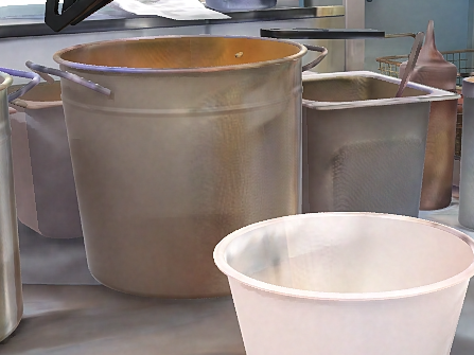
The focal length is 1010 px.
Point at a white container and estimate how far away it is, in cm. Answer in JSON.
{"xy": [337, 302], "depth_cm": 56.5}
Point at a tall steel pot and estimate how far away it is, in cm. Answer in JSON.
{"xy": [179, 155], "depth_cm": 78.2}
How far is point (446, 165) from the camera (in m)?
1.065
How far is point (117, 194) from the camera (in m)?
0.805
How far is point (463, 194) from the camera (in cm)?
100.4
